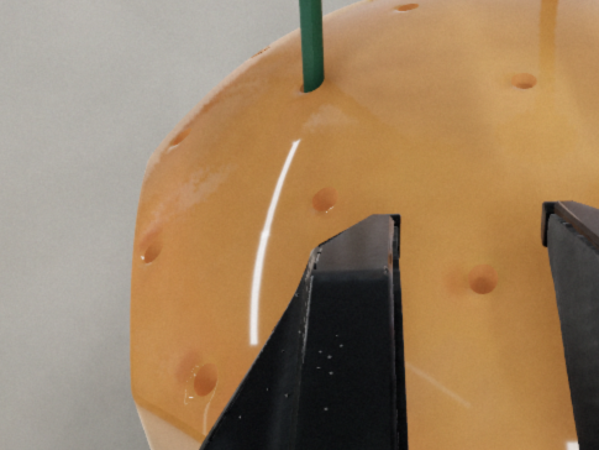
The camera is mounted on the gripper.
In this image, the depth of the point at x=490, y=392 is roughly 122 millimeters.
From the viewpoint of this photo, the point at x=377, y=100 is 152 millimeters away.
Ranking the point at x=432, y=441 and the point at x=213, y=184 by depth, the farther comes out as the point at x=213, y=184.
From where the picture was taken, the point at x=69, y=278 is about 447 millimeters away.
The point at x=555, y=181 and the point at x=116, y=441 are 289 millimeters apart.
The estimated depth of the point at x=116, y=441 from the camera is 382 millimeters.
